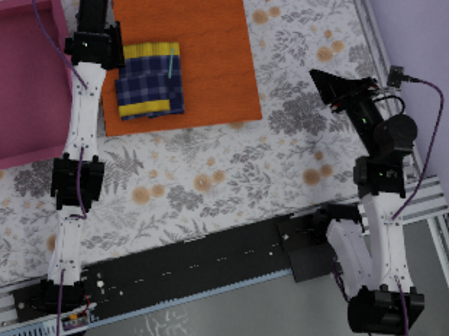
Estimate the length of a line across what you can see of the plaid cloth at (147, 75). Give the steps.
Physical size ≈ 17.5 cm
Edges: (144, 42), (151, 118)
Size in pixels = √((151 - 144)² + (118 - 42)²) = 76 px
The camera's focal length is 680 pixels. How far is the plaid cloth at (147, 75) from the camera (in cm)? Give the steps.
Distance = focal length · physical size / size in pixels = 680 · 17.5 / 76 = 156.6 cm
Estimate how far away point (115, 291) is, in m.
1.497
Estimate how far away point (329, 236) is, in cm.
143.1
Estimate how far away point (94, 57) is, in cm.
123.7
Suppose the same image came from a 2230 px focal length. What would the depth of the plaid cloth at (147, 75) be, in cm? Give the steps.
Distance = focal length · physical size / size in pixels = 2230 · 17.5 / 76 = 513.5 cm
